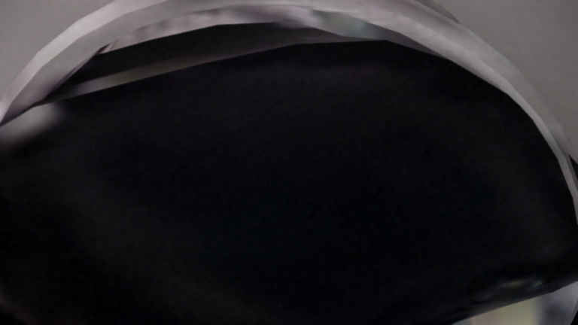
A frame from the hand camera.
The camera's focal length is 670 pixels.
Between pixel x=119, y=43 and pixel x=28, y=72, the one that comes first in depth is pixel x=28, y=72.
Pixel x=238, y=241 sits 87 millimeters from the camera.
The distance from pixel x=68, y=61 to pixel x=564, y=144 is 59 millimeters.
